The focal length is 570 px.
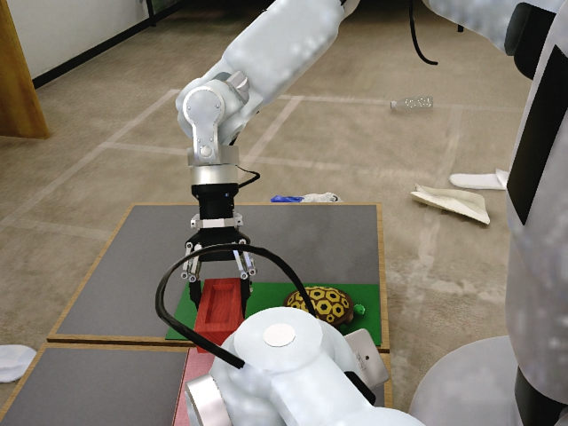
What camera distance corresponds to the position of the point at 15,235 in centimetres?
180.0

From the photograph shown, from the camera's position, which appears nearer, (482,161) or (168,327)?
(168,327)

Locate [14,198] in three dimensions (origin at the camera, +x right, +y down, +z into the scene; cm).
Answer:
(-93.9, -5.1, 200.2)

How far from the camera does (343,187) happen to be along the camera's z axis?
1.90 m

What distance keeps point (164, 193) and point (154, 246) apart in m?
0.71

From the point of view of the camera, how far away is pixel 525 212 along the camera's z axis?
0.51m

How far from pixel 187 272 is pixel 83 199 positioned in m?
1.25

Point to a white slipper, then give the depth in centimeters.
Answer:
[467, 182], 186.3 centimeters

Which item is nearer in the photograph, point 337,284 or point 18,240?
point 337,284

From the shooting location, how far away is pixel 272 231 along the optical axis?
129.1 centimetres

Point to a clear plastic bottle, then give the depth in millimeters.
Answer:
(406, 102), 2357 millimeters

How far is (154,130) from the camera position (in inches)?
94.65

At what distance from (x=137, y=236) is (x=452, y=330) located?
2.477 ft

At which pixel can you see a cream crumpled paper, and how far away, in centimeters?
(467,207), 171.3 centimeters

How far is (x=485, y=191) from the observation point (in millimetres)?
1819

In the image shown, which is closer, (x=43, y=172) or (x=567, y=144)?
(x=567, y=144)

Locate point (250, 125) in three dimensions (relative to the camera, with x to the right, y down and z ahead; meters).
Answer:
(-0.138, -0.362, 2.379)

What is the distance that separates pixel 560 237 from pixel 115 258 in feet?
3.21

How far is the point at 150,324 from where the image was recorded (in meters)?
1.06

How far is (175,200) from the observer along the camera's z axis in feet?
6.27
